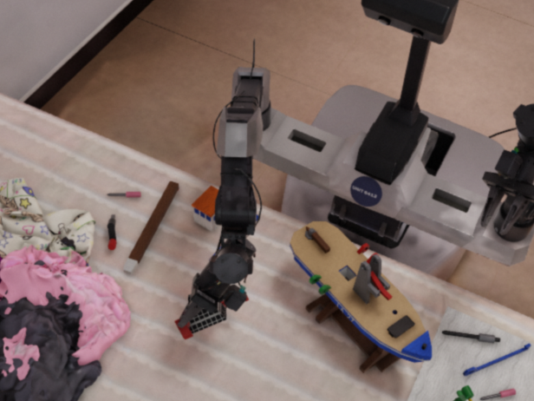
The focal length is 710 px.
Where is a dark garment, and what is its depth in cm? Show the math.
Position in the image: (54, 314)
Opposite edges: (18, 301), (77, 331)
Size in pixels = sqrt((77 - 18)^2 + (331 - 301)^2) = 66 px
True size ≈ 12.9 cm
Distance from the camera = focal length * true size / size in pixels = 710 * 12.9 / 66 = 138.8 cm
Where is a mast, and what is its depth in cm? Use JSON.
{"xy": [132, 263], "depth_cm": 155.1}
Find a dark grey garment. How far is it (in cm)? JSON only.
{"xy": [55, 361], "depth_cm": 136.8}
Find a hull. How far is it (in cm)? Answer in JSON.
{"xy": [358, 303], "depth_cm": 141.7}
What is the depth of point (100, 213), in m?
1.64
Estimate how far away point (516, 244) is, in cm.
162.0
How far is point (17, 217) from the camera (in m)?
1.57
